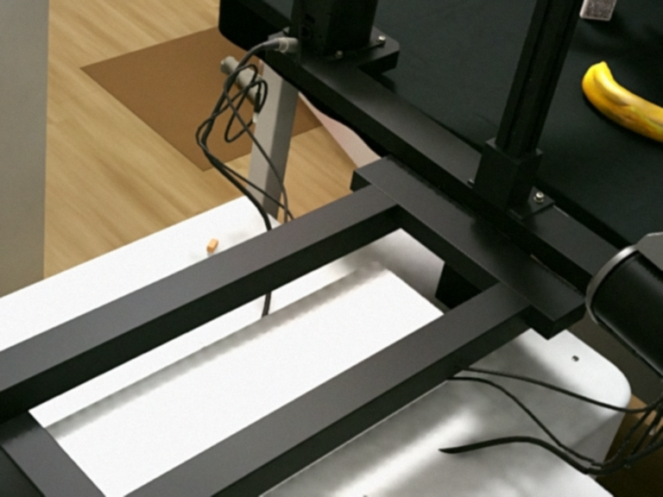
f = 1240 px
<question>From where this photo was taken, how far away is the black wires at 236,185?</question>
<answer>about 133 cm</answer>
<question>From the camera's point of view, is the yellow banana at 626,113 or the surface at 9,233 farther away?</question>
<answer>the surface at 9,233</answer>
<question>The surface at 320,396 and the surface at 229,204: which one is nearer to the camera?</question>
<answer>the surface at 320,396</answer>
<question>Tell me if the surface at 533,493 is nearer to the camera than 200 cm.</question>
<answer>yes</answer>
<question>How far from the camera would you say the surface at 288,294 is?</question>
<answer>about 132 cm</answer>
